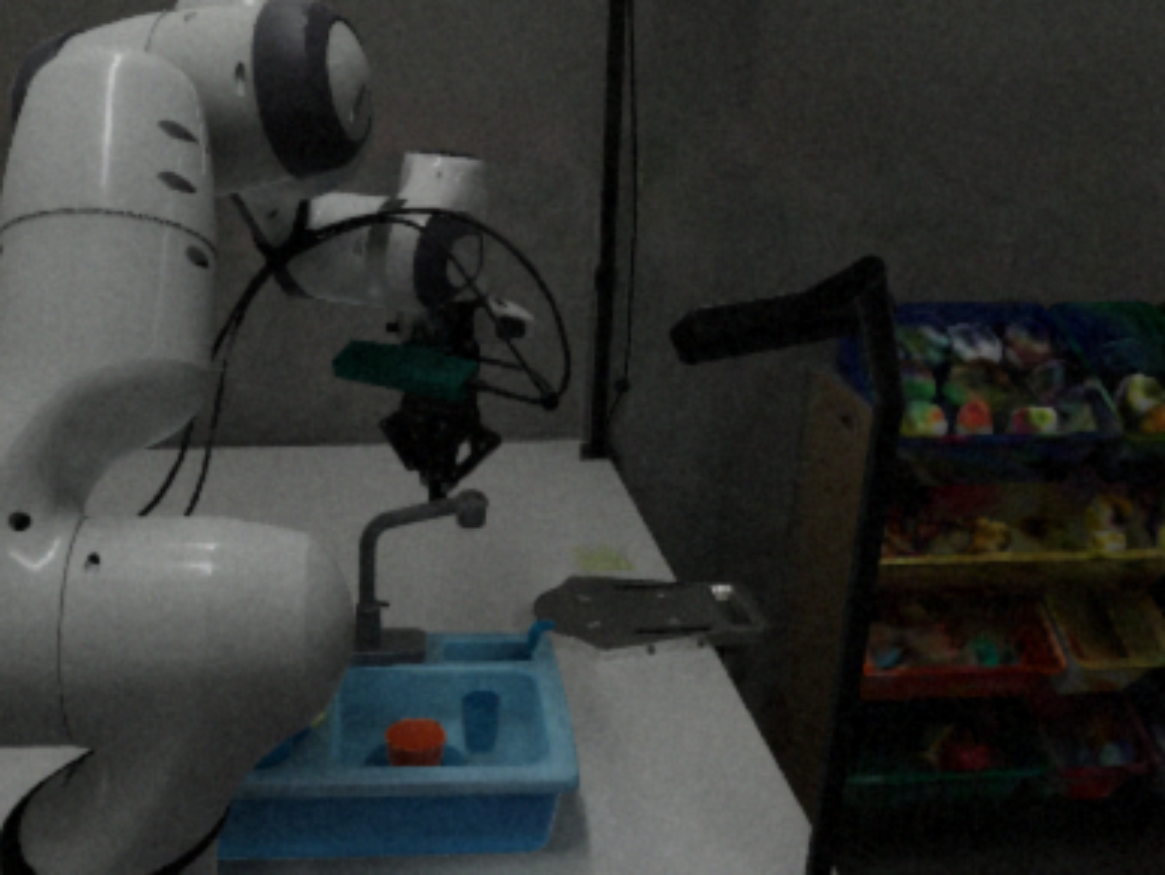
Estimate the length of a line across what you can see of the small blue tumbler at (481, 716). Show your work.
True span ≈ 6.4 cm
Opposite edges: (481, 687), (481, 753)
Apparent span = 753 - 687 = 66 px
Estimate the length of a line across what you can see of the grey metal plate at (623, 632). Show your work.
True span ≈ 28.1 cm
Opposite edges: (534, 606), (766, 637)
Apparent span = √((766 - 534)² + (637 - 606)²) = 234 px
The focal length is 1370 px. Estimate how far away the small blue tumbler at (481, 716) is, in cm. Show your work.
Distance = focal length · true span / apparent span = 1370 · 6.4 / 66 = 132.8 cm
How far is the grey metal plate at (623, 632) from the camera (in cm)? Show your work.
Distance = focal length · true span / apparent span = 1370 · 28.1 / 234 = 164.5 cm
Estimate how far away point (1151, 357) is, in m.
2.231
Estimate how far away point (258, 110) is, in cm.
75.8
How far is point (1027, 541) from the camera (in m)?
2.261
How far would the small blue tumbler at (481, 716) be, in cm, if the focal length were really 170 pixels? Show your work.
Distance = focal length · true span / apparent span = 170 · 6.4 / 66 = 16.5 cm
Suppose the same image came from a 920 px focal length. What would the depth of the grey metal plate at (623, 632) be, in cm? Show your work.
Distance = focal length · true span / apparent span = 920 · 28.1 / 234 = 110.5 cm
